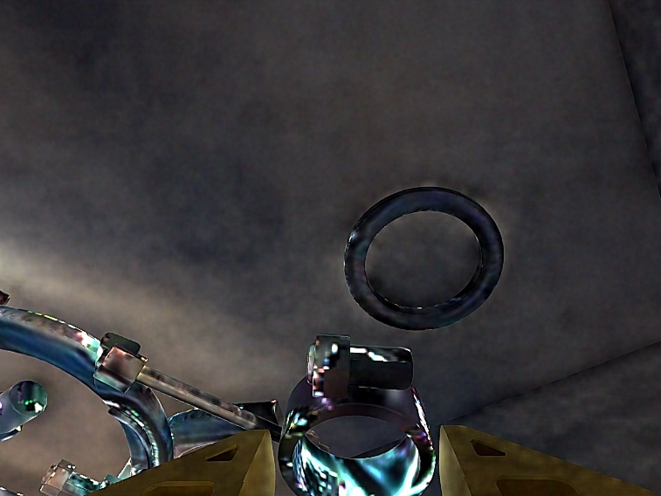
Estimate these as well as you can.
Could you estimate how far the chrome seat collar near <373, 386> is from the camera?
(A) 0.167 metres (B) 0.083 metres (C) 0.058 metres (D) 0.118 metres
(B) 0.083 metres
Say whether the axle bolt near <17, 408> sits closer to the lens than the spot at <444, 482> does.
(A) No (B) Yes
(A) No
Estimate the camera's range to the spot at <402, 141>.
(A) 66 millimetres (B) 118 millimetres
(B) 118 millimetres
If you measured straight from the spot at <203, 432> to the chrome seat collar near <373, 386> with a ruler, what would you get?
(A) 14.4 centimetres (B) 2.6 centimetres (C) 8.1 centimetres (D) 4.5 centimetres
(C) 8.1 centimetres
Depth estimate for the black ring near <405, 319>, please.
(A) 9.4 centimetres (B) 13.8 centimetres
(B) 13.8 centimetres
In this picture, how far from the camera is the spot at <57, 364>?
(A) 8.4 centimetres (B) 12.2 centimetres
(B) 12.2 centimetres
